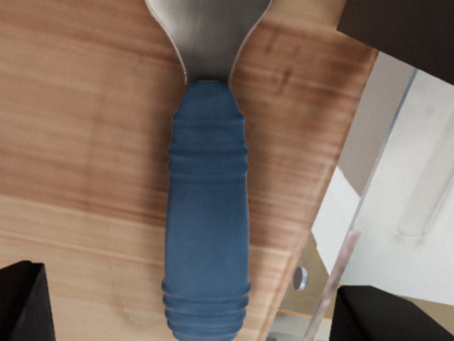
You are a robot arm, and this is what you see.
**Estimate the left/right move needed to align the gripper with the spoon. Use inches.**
0.2 inches to the right

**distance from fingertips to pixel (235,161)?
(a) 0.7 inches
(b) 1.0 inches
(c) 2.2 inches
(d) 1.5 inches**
(d) 1.5 inches

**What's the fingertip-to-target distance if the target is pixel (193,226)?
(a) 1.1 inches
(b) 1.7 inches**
(a) 1.1 inches

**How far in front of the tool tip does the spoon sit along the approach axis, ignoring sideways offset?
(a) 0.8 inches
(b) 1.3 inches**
(b) 1.3 inches

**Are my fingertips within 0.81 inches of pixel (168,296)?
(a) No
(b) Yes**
(a) No

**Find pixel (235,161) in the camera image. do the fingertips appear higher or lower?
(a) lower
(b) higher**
(a) lower

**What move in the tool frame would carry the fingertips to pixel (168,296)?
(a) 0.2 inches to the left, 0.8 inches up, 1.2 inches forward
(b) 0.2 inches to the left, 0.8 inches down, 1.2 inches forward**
(b) 0.2 inches to the left, 0.8 inches down, 1.2 inches forward

